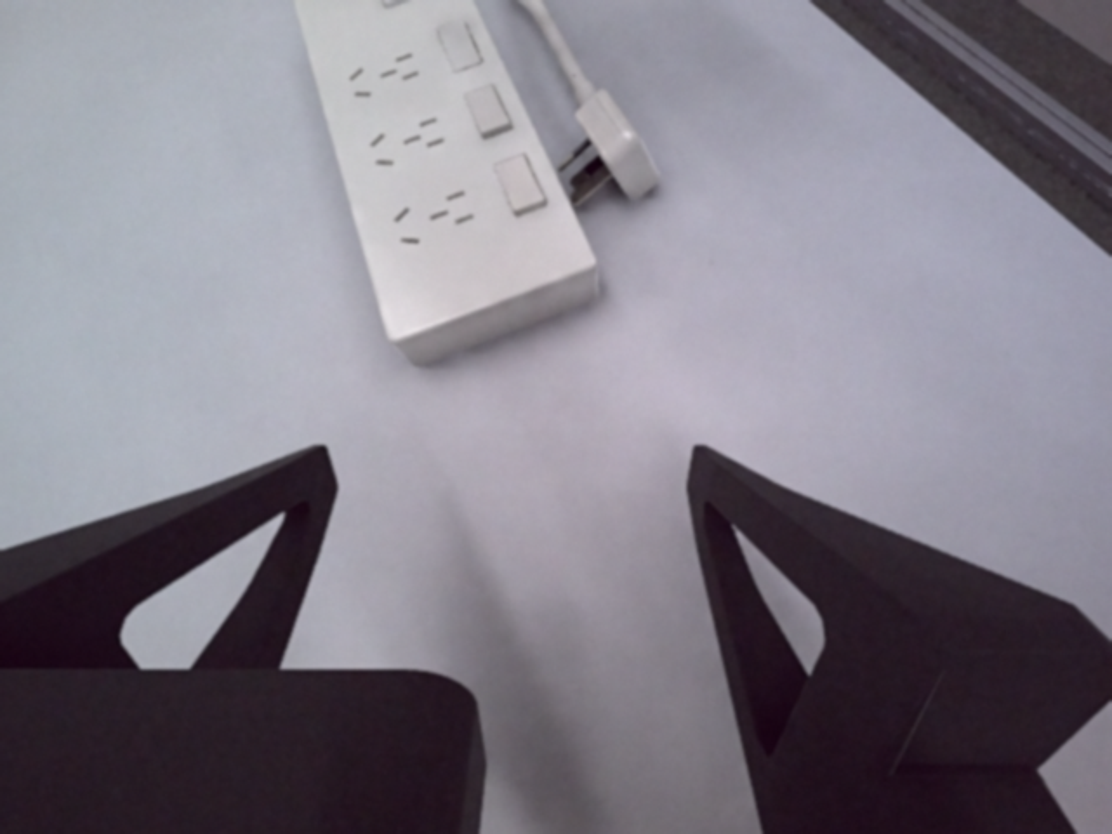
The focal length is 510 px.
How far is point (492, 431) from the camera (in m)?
0.201
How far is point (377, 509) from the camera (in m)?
0.196
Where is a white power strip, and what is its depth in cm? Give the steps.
Location: (435, 256)
Edge pixels: (344, 186), (536, 132)
Size in pixels = √((536 − 344)² + (186 − 132)²) = 199 px
Actual size ≈ 8.6 cm
Distance from the camera = focal length × actual size ÷ size in pixels = 510 × 8.6 ÷ 199 = 22.0 cm
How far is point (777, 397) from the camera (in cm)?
19.4
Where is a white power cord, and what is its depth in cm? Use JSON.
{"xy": [629, 162], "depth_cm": 20.5}
